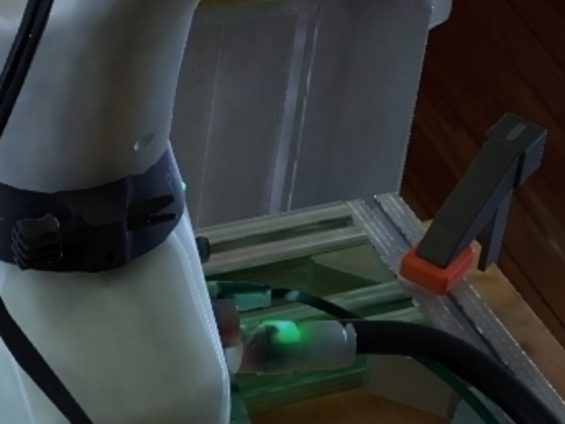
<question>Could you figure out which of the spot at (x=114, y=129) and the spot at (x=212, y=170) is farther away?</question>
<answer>The spot at (x=212, y=170).</answer>
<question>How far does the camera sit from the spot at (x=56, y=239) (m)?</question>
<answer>1.21 m.</answer>
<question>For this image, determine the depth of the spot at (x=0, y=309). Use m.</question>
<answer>1.17 m.</answer>
